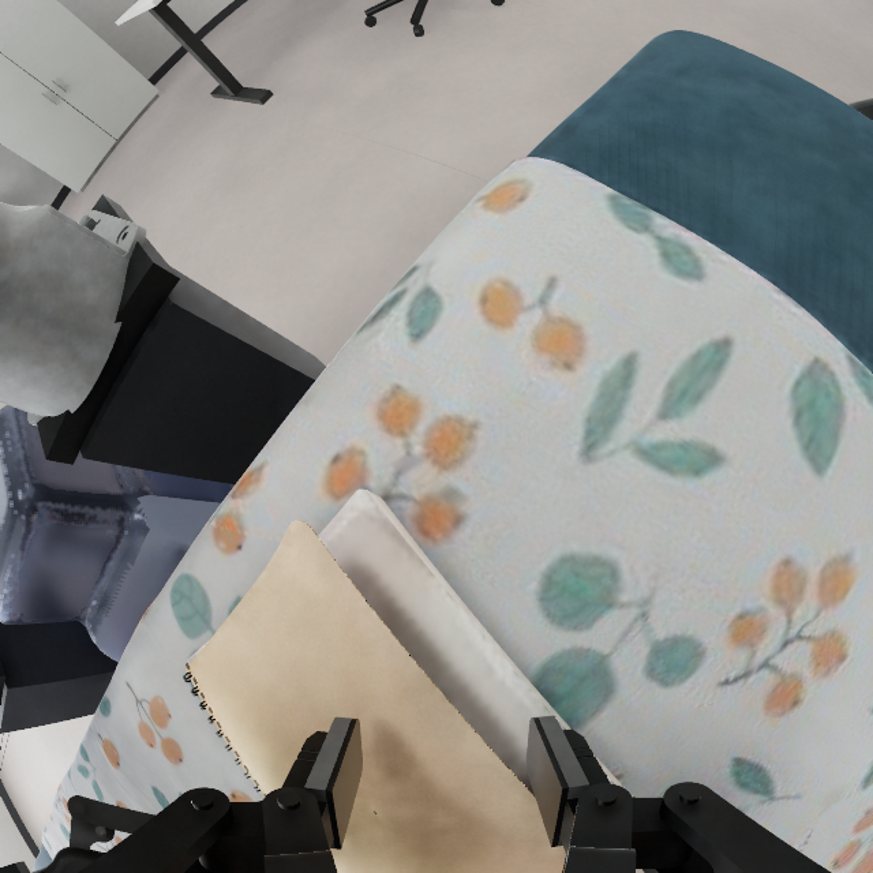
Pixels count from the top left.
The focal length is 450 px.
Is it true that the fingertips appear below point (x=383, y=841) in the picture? No
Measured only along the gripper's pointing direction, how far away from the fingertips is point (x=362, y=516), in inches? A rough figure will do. About 2 in
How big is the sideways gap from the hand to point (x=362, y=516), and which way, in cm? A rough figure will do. 3 cm left
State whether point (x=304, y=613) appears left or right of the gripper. Left
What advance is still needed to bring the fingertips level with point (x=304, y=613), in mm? About 33 mm
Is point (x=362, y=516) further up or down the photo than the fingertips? Up
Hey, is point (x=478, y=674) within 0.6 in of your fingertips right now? No
